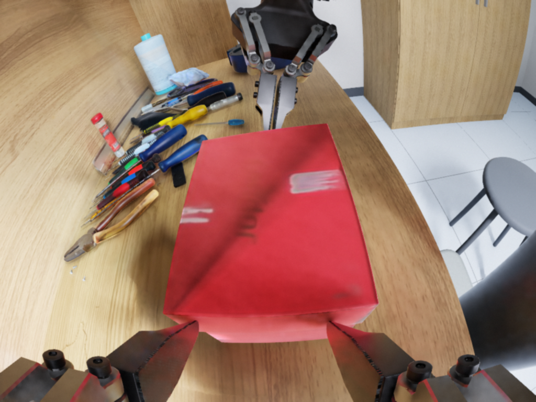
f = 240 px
Query: How much should the claw move across and up or down to aim at the yellow screwdriver at [201, 112]?
[a] 116 mm to the right, 246 mm up [b] 116 mm to the right, 246 mm down [c] 116 mm to the left, 246 mm up [d] 116 mm to the left, 246 mm down
Result: c
Query: By how much should the gripper move forward to bring its tips level with the red capped tube at [107, 136]?
[a] 241 mm [b] 378 mm
Result: a
Query: How much more forward travel do the fingers need to be level with the pliers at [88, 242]?
[a] 336 mm [b] 155 mm
Result: b
